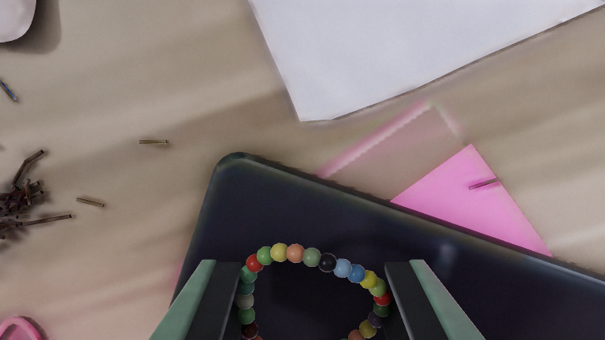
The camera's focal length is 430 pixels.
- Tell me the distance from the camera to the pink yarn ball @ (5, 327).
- 17.0 centimeters.
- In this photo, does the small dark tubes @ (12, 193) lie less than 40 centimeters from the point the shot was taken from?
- Yes.
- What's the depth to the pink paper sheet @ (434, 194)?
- 15.8 centimeters.
